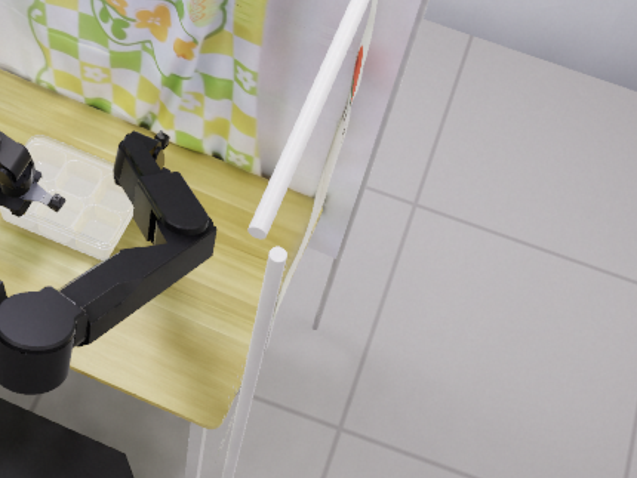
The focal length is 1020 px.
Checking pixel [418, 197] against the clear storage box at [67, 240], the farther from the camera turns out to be pixel [418, 197].
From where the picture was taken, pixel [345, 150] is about 216 cm away.
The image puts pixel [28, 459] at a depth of 240 cm.
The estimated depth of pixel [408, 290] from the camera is 308 cm.
